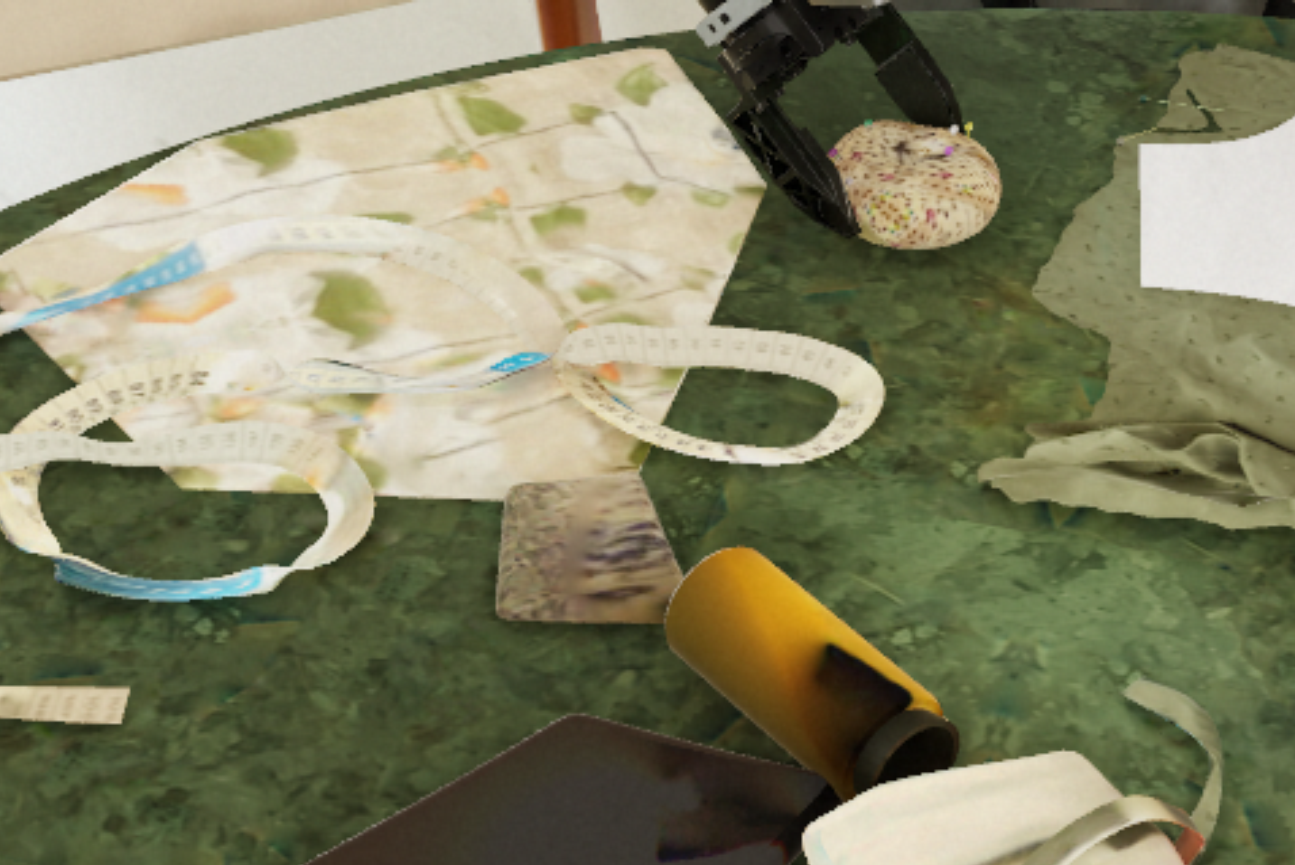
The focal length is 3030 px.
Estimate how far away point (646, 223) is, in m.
1.387
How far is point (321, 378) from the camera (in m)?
1.296
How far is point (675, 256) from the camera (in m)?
1.368
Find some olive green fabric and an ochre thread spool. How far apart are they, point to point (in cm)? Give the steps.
Olive green fabric: at (1242, 429), depth ≈ 127.5 cm
Ochre thread spool: at (768, 635), depth ≈ 111.3 cm
Offset across the image ≈ 22.3 cm
Depth offset = 127.5 - 111.3 = 16.2 cm
Straight-line distance = √(offset across the image² + depth offset²) = √(22.3² + 16.2²) = 27.6 cm
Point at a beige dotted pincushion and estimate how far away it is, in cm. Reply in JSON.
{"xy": [889, 183], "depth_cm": 136.1}
